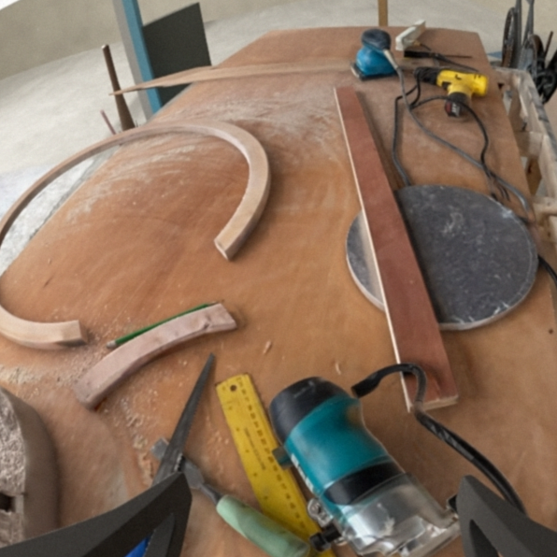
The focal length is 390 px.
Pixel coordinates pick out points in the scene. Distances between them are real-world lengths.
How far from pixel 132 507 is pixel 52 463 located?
37.8cm

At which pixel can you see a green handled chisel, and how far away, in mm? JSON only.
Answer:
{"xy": [277, 544], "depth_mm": 266}

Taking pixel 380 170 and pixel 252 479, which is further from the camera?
pixel 380 170

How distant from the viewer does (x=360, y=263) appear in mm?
472

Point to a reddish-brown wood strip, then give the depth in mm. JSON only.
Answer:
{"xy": [397, 277], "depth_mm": 421}

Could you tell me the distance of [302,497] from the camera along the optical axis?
1.031ft

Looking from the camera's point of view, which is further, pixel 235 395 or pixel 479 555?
pixel 235 395

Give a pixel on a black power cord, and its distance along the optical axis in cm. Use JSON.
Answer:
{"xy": [500, 478], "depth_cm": 17.5}

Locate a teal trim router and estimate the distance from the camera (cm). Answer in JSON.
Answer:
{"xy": [403, 523], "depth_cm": 22.7}

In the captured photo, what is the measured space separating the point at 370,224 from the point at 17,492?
517mm

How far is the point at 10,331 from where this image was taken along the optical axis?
0.489 metres

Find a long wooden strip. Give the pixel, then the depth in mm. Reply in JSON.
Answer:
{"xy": [192, 73], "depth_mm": 1140}

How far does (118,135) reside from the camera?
0.865 m

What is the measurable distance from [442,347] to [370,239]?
0.584 ft

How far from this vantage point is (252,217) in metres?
0.560

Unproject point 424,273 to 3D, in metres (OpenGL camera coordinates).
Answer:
(0.173, 0.004, -0.441)

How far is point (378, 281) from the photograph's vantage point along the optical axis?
44.7 cm

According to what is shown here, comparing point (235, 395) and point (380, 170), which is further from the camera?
point (380, 170)

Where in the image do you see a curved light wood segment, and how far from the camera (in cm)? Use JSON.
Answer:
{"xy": [172, 338], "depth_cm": 44.2}

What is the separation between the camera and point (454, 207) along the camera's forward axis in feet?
1.660

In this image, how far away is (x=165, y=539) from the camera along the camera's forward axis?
10.3 centimetres

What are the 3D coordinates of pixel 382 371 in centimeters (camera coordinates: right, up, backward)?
(9.0, -8.5, -33.4)

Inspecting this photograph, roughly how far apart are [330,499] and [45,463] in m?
0.306
